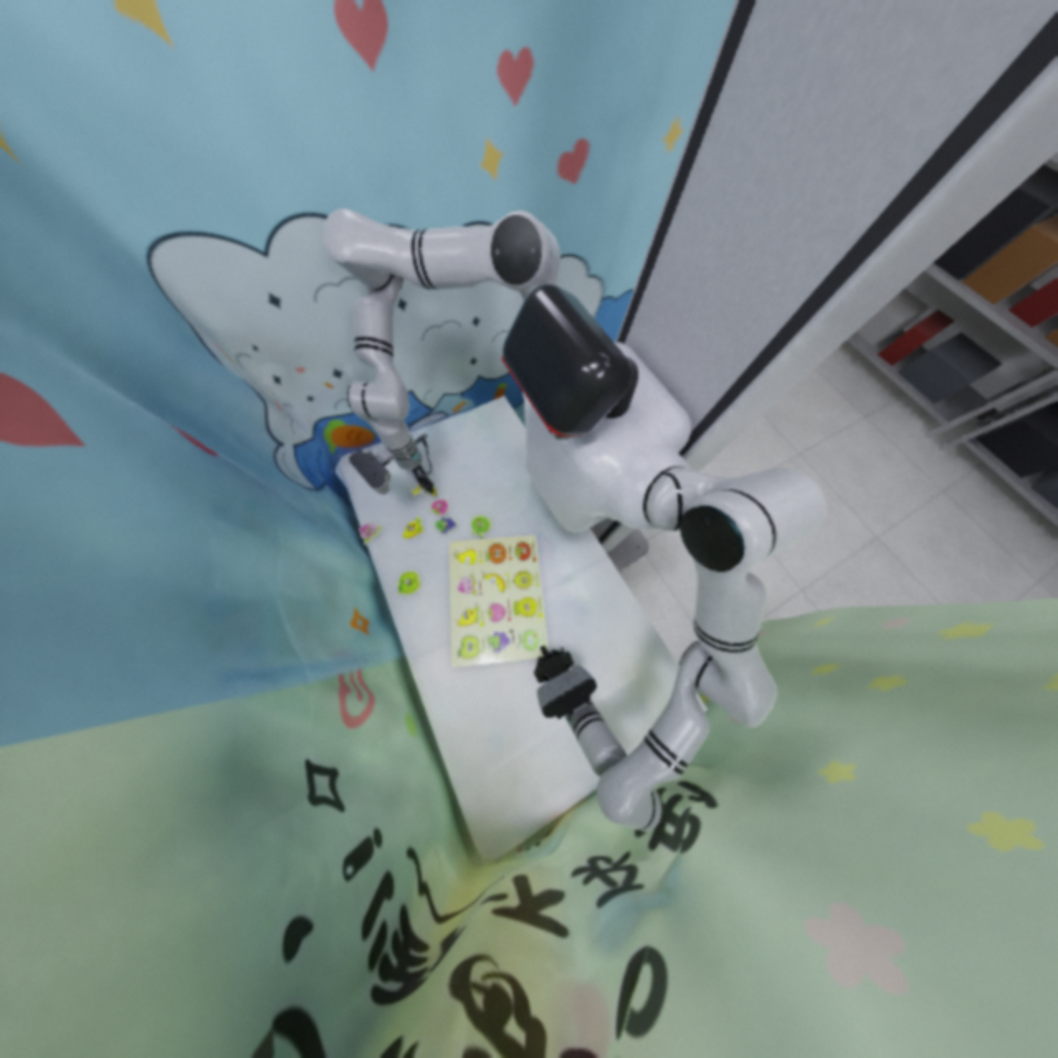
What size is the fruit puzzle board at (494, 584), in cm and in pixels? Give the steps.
Real span ≈ 29.7 cm
Edges: (491, 539), (500, 662)
Apparent span = sqrt((500 - 491)^2 + (662 - 539)^2) = 123 px
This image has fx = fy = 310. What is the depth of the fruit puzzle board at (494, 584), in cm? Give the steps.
Distance from the camera = focal length * real span / apparent span = 310 * 29.7 / 123 = 74.9 cm
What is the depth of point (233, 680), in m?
0.303
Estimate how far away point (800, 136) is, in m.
0.242
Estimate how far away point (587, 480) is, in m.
0.434
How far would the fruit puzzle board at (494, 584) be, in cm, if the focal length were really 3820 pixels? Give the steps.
Distance from the camera = focal length * real span / apparent span = 3820 * 29.7 / 123 = 922.4 cm
